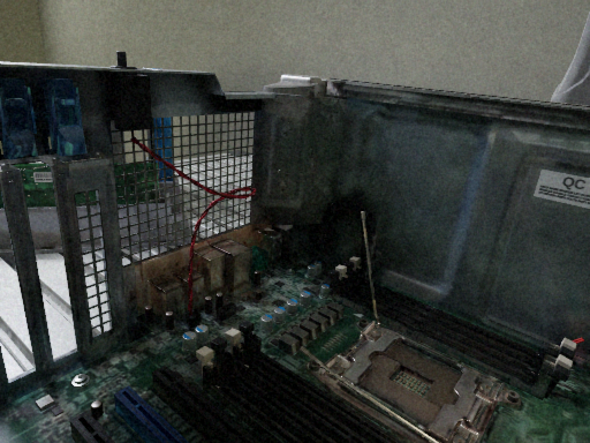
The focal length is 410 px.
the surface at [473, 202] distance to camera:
0.27 m.
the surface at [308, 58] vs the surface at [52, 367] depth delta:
1.04 m.
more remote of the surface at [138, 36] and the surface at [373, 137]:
The surface at [138, 36].
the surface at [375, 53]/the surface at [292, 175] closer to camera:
The surface at [292, 175].
